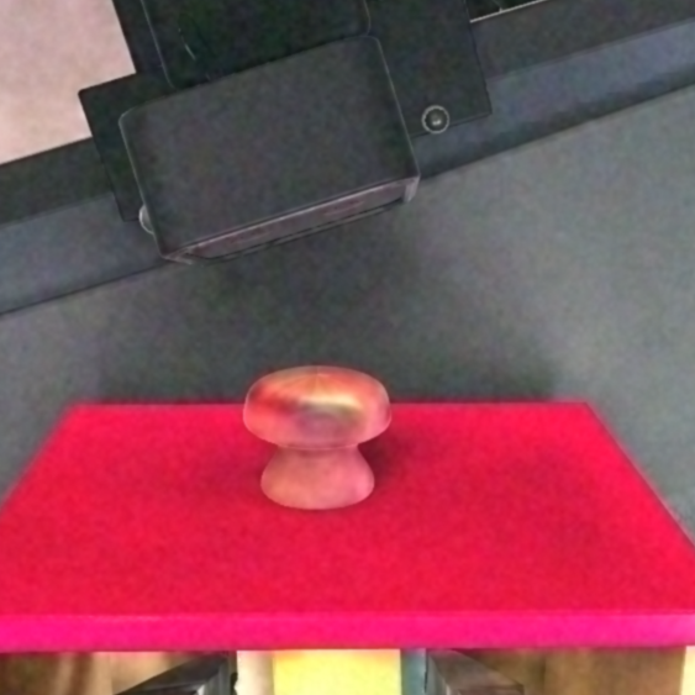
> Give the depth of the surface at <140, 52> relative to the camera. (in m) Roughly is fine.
Approximately 0.22 m.
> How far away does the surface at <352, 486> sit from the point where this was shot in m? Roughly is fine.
Approximately 0.17 m.
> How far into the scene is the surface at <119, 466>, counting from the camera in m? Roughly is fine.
Approximately 0.19 m.
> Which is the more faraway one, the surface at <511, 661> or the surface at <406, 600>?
The surface at <511, 661>.
